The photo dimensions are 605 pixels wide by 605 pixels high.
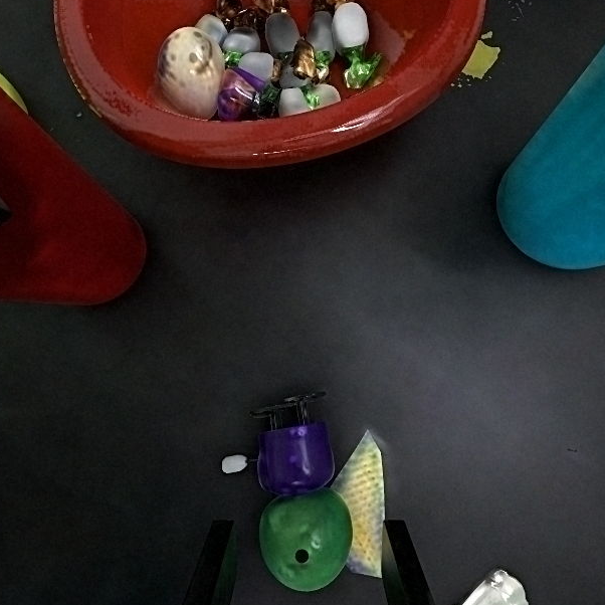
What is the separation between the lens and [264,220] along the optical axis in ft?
0.524

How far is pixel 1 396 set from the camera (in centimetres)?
15.2

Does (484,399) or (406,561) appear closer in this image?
(406,561)

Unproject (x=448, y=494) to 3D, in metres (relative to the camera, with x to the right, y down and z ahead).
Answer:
(0.061, 0.080, 0.136)

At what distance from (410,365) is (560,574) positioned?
0.097 meters

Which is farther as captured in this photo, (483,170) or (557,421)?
(483,170)

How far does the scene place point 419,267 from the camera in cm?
15.2

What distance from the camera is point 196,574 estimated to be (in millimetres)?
88

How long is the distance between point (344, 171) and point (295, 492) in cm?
14.6

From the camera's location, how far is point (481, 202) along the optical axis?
0.156 m

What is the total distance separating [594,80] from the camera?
9.0 centimetres

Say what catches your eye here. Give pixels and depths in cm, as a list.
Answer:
- sweet [316, 23]: 16.6 cm
- doll [295, 519]: 11.0 cm

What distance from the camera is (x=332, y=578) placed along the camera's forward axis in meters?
0.108

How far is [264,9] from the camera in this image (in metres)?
0.169

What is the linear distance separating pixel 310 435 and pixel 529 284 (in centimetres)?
12.2

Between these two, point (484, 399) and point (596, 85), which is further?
point (484, 399)

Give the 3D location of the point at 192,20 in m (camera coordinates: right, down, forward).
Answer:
(-0.061, -0.157, 0.171)

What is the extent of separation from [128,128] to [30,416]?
135 mm
